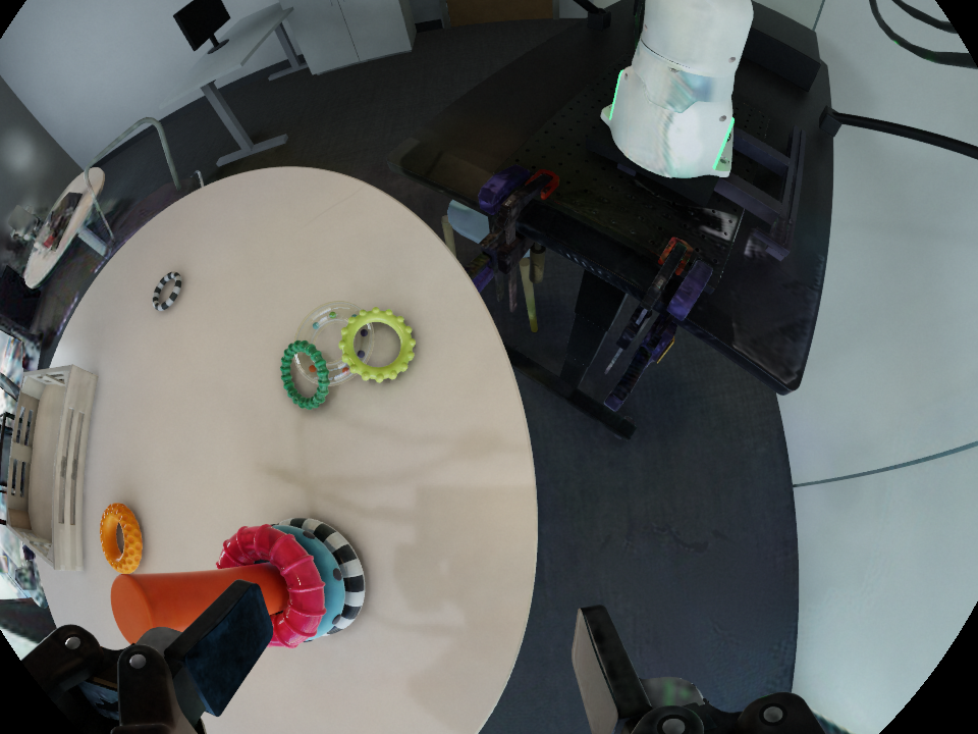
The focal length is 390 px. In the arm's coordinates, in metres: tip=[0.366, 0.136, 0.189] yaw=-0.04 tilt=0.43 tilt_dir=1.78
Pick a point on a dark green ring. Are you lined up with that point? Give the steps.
Dark green ring: at (324, 386)
Where the gripper would land: (486, 536)
Gap right in the image ≈ -0.136 m
Gap up in the image ≈ 0.119 m
Image right, in the arm's axes = (cos(yaw), sin(yaw)) = (cos(-0.04), sin(-0.04)) = (0.999, -0.040)
Image up, in the arm's axes = (-sin(yaw), cos(yaw)) = (0.040, 0.999)
Move = gap right × image right + gap up × image up = -0.136 × (0.999, -0.040) + 0.119 × (0.040, 0.999) = (-0.131, 0.124) m
Target = tip + move = (0.366, 0.136) + (-0.131, 0.124) = (0.235, 0.260) m
Length of the move = √((-0.131)² + 0.124²) = 0.180 m
Lined up (within 0.02 m)? 0.180 ≥ 0.02, so no
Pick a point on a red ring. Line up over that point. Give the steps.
Red ring: at (277, 552)
Where the gripper would land: (486, 536)
Gap right in the image ≈ -0.131 m
Gap up in the image ≈ -0.016 m
Image right, in the arm's axes = (cos(yaw), sin(yaw)) = (cos(-0.04), sin(-0.04)) = (0.999, -0.040)
Image up, in the arm's axes = (-sin(yaw), cos(yaw)) = (0.040, 0.999)
Move = gap right × image right + gap up × image up = -0.131 × (0.999, -0.040) + (-0.016) × (0.040, 0.999) = (-0.132, -0.011) m
Target = tip + move = (0.366, 0.136) + (-0.132, -0.011) = (0.234, 0.125) m
Length of the move = √((-0.132)² + (-0.011)²) = 0.132 m
Lined up before the move (within 0.02 m)? 0.132 ≥ 0.02, so no
